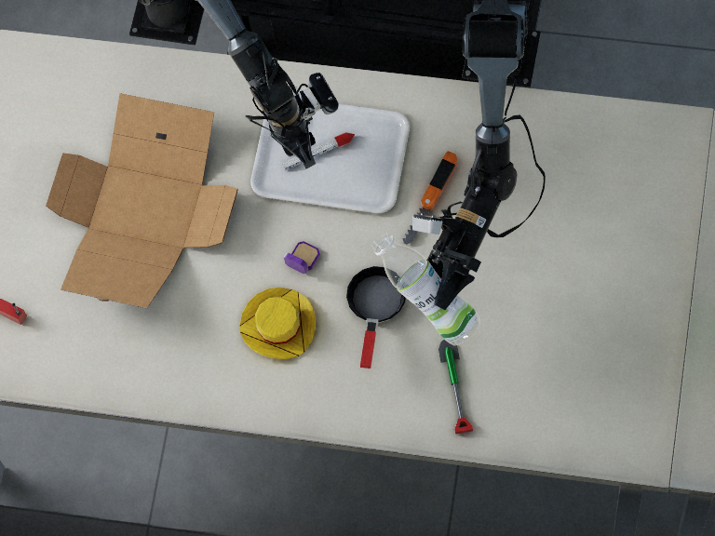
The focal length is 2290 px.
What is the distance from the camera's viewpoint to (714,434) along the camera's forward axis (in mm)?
3811

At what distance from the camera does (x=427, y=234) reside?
398.3 cm

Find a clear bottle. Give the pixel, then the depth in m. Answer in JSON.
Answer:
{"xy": [412, 273], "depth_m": 3.720}

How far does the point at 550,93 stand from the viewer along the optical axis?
406.6 cm

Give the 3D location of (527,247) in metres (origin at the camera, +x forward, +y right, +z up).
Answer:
(3.961, 0.294, 0.035)

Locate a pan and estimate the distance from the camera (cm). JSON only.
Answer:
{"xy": [377, 290], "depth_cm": 394.7}

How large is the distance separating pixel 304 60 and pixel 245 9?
1.645ft

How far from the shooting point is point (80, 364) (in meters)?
3.938

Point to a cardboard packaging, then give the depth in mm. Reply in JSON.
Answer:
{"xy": [138, 189], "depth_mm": 4048}

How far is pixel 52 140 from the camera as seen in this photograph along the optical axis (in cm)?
409.8

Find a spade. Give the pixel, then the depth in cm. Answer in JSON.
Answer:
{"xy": [451, 352], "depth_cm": 388.8}

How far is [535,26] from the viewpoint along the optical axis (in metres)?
4.102

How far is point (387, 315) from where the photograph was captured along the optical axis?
3.929 metres

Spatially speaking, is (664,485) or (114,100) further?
(114,100)

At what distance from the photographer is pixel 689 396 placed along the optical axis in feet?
12.589

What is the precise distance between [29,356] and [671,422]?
110.5 centimetres

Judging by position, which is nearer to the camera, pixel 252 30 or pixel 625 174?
pixel 625 174

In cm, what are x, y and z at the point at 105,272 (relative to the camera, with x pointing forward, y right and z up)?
(393.8, -43.4, -0.7)

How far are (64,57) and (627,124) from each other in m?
1.026

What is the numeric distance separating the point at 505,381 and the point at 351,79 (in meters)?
0.635

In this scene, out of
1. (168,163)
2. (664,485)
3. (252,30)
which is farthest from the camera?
(252,30)

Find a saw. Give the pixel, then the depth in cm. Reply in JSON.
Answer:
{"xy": [442, 173], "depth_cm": 400.1}

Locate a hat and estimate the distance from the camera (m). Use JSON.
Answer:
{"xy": [291, 314], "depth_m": 3.900}
